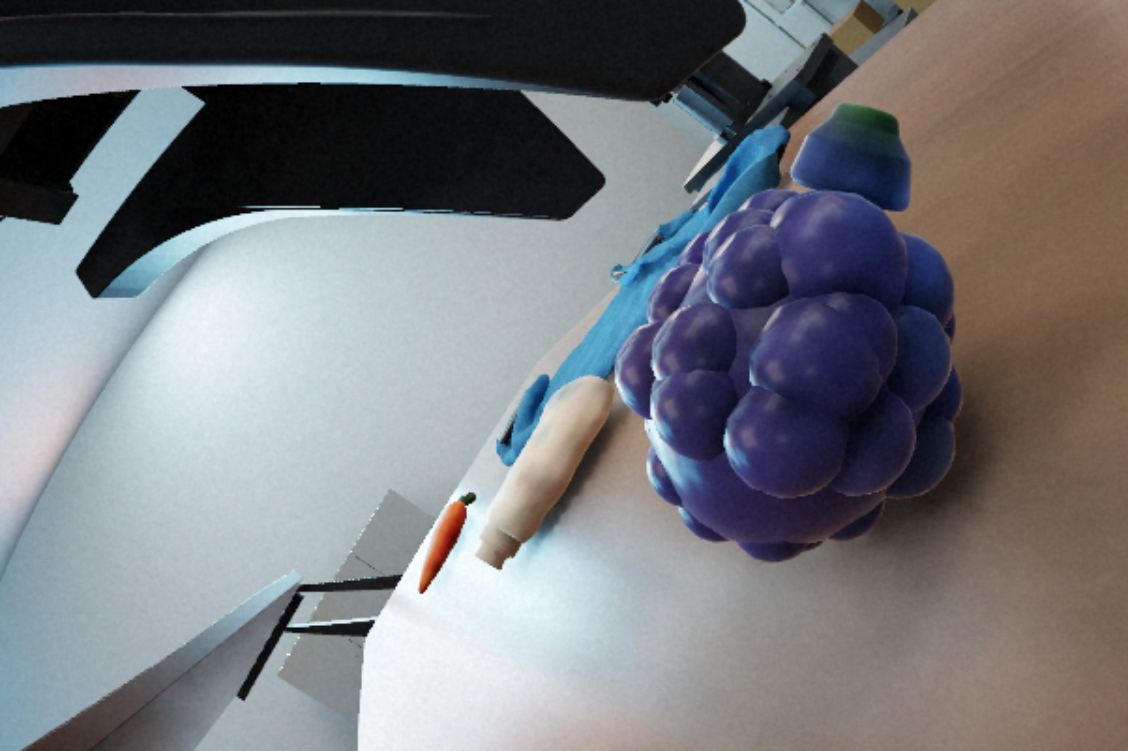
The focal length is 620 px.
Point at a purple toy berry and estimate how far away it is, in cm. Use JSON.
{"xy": [776, 392], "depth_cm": 6.5}
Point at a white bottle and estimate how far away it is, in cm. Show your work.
Position in the image: (544, 485)
Edges: (488, 563), (596, 376)
Size in pixels = √((596 − 488)² + (563 − 376)²) = 216 px
Real size ≈ 9.6 cm
Distance from the camera = focal length × real size / size in pixels = 620 × 9.6 / 216 = 27.6 cm
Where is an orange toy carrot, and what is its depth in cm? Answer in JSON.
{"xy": [458, 515], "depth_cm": 47.3}
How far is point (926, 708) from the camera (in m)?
0.06
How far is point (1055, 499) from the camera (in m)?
0.06
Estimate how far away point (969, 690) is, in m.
0.06
